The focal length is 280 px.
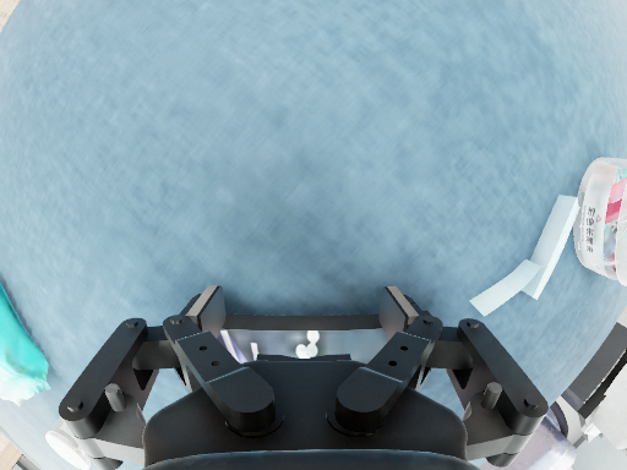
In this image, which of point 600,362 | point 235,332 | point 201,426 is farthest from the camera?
point 600,362

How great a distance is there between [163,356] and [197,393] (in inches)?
1.61

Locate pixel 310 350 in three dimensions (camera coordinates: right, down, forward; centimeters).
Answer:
(-0.2, 6.3, 14.4)

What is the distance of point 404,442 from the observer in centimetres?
5.0

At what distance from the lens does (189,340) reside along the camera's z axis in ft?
0.261

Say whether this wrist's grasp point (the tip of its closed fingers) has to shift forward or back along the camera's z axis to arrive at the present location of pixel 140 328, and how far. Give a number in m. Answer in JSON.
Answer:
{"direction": "back", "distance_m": 0.063}

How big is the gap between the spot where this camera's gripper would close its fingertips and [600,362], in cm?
49.3

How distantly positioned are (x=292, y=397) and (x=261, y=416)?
0.016m

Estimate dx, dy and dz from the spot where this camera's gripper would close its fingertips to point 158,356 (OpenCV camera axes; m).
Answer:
(-0.055, 0.013, -0.060)

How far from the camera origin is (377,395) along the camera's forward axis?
57mm

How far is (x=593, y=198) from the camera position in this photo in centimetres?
13.1

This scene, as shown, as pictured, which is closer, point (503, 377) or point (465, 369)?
point (503, 377)

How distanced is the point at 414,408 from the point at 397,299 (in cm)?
7.0

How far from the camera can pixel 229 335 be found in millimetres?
140

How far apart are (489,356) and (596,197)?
0.167 metres

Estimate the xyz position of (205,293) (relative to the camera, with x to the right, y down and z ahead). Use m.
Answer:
(-0.053, 0.029, 0.129)

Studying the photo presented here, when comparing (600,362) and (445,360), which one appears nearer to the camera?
(445,360)

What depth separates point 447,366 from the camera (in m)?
0.099

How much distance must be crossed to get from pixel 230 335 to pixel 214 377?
8.0 centimetres

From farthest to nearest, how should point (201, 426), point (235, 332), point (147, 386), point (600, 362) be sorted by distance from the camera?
1. point (600, 362)
2. point (235, 332)
3. point (147, 386)
4. point (201, 426)

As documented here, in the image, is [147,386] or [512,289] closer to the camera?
[147,386]

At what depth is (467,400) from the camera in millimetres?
80

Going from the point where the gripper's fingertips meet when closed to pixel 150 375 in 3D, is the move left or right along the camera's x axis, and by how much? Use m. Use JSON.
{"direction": "left", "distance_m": 0.059}

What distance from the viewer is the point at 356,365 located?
0.081 meters

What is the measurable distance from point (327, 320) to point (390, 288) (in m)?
0.039

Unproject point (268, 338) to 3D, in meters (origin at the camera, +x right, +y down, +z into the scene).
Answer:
(-0.024, 0.055, 0.141)

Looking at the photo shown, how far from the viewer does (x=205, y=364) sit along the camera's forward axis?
69mm
